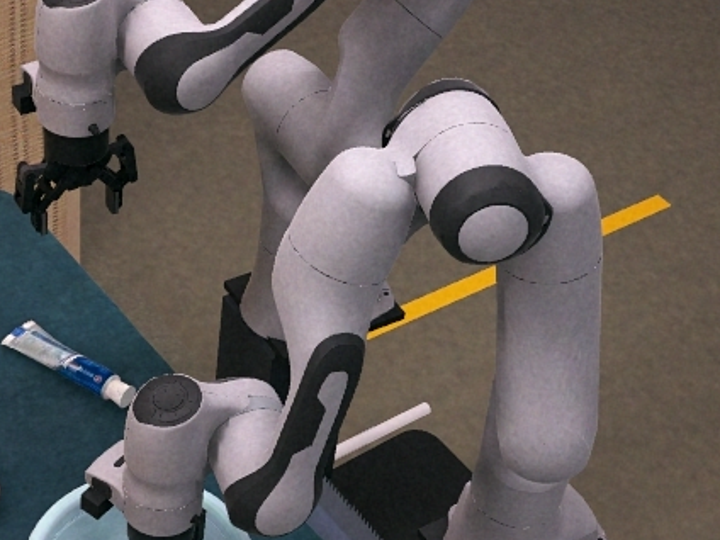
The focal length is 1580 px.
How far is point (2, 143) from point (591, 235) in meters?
1.688

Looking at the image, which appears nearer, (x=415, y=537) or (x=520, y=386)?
(x=520, y=386)

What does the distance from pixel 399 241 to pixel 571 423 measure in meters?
0.287

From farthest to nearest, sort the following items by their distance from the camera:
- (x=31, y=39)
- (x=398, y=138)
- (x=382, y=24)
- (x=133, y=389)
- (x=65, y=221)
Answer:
(x=65, y=221) > (x=31, y=39) > (x=133, y=389) > (x=382, y=24) > (x=398, y=138)

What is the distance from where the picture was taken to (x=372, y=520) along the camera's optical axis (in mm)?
2715

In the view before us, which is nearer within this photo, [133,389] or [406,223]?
[406,223]

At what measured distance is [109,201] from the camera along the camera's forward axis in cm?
193.4

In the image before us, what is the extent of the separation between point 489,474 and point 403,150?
18.25 inches

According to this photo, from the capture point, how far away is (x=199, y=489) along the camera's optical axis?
1.702 metres

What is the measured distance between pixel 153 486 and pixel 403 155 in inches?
17.50

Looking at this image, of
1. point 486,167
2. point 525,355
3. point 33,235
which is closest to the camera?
point 486,167

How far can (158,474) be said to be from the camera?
1.645 m

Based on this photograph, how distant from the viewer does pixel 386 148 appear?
154.7cm

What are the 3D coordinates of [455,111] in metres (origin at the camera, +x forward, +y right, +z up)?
(1.522, 0.092, 0.153)

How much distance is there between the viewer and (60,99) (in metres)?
1.748

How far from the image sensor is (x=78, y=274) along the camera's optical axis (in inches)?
89.48

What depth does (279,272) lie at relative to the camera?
156.6cm

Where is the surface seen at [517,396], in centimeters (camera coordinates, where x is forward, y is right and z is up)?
(166.4, 16.5, -13.3)

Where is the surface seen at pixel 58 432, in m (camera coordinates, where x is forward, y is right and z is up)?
(2.057, -0.389, -0.209)

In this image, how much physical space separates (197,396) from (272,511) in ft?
0.462

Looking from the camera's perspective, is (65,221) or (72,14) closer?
(72,14)

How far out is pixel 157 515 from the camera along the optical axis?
169.0cm

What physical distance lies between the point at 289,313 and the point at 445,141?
0.759 feet
